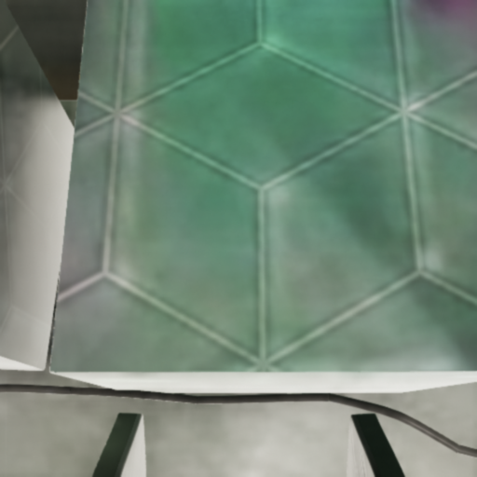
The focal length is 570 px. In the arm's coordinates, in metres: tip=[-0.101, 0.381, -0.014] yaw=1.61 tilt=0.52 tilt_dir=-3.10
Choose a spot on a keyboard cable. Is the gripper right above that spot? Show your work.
Keyboard cable: at (454, 445)
Spot straight below the gripper: (245, 431)
Error right in the picture: about 0.067 m
Error up in the picture: about -0.004 m
Picture right, in the arm's axes = (cos(yaw), sin(yaw)) = (cos(1.61), sin(1.61)) = (-0.039, 0.999)
Picture up, in the arm's axes = (-sin(yaw), cos(yaw)) = (-0.999, -0.039)
Move = error right * picture right + error up * picture up = 0.067 * (-0.039, 0.999) + (-0.004) * (-0.999, -0.039) = (0.001, 0.067) m
Target = tip + move = (-0.101, 0.381) + (0.001, 0.067) = (-0.100, 0.448) m
Length of the move = sqrt(0.001^2 + 0.067^2) = 0.067 m
Lined up (within 0.02 m)? 0.067 >= 0.02, so no
